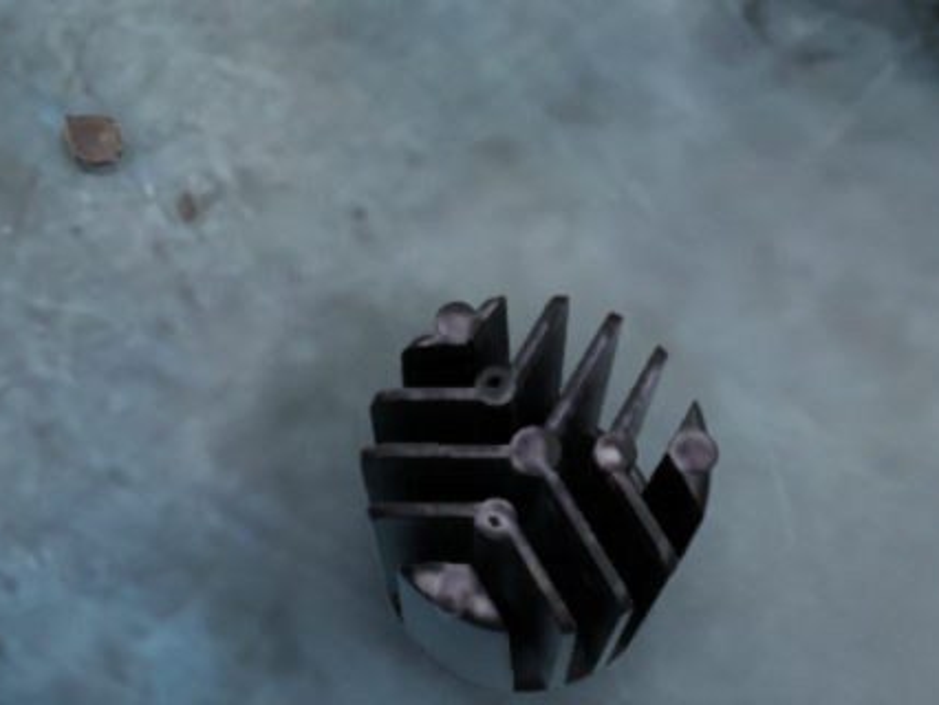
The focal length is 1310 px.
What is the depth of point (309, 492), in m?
0.237
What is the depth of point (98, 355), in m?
0.246
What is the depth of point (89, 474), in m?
0.239
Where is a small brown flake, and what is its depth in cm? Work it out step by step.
Pixel: (84, 142)
Edges: (68, 141), (125, 141)
Apparent size = 125 - 68 = 57 px
Real size: about 1.1 cm
Depth = focal length * real size / apparent size = 1310 * 1.1 / 57 = 25.3 cm
